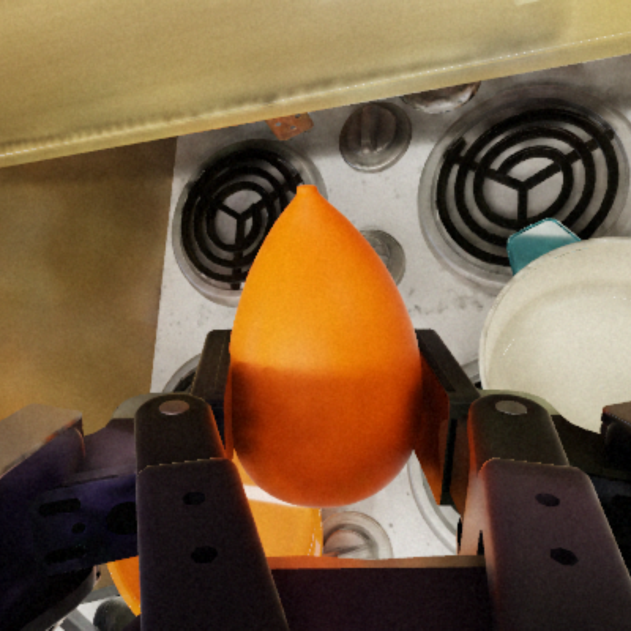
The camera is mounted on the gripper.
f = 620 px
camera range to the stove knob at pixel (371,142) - 0.426 metres
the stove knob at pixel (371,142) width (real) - 0.036 metres
